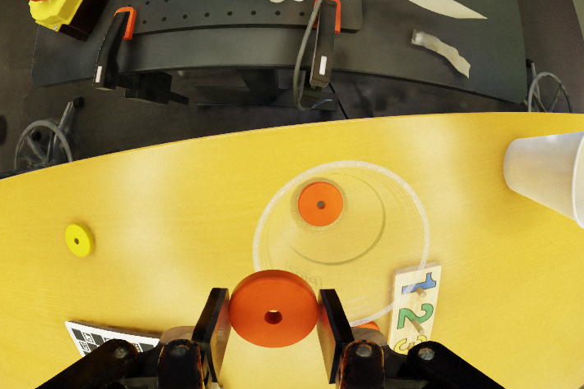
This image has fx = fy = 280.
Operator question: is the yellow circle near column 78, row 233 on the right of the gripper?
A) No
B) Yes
A)
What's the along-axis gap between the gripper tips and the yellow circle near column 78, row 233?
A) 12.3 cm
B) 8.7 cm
A)
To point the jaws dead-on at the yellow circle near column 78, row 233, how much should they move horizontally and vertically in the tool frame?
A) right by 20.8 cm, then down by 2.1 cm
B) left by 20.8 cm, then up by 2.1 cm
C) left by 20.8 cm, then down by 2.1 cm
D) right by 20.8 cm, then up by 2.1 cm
C)
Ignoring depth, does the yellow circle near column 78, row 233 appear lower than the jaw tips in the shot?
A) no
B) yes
A)
